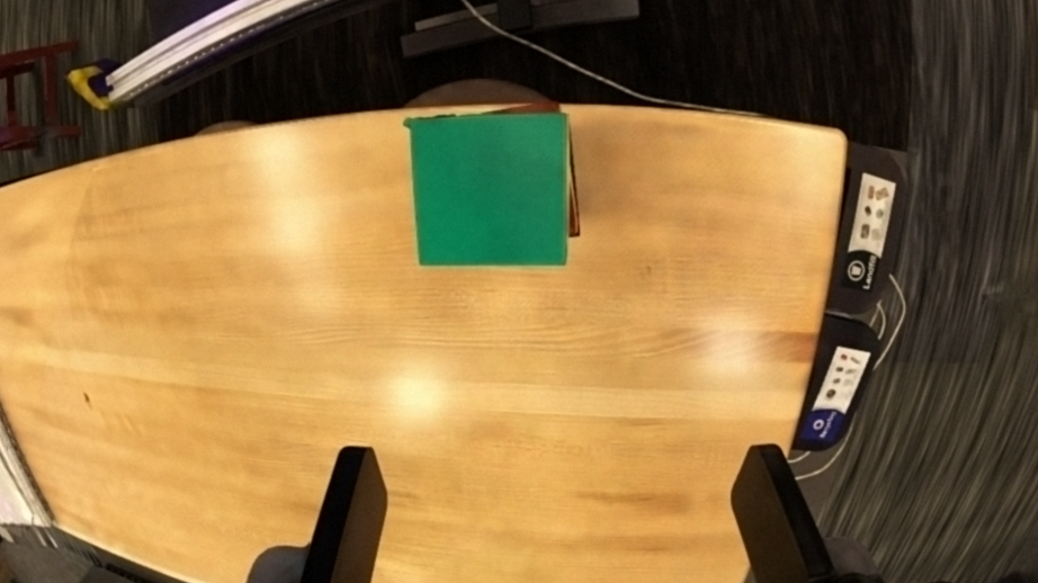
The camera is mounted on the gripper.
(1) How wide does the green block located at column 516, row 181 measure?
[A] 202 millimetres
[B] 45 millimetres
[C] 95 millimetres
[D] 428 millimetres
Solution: [B] 45 millimetres
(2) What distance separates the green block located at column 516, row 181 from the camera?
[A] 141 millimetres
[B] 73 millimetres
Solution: [A] 141 millimetres
